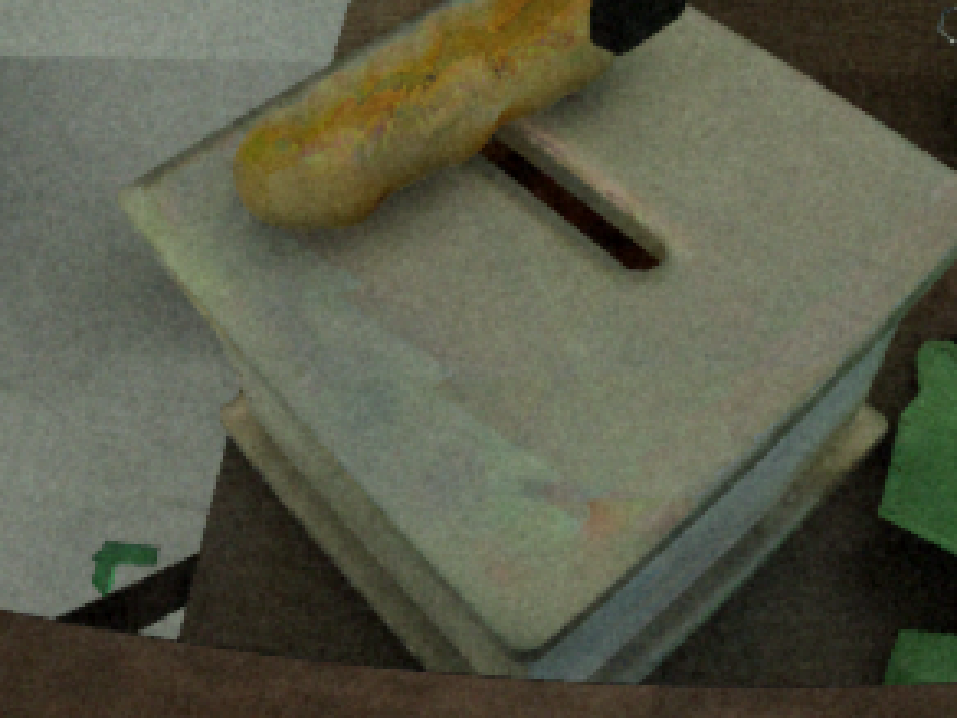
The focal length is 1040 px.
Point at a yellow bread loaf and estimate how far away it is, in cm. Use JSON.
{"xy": [339, 152], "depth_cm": 21.9}
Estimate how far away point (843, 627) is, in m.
0.27
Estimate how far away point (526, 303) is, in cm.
21.3
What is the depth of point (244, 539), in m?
0.30
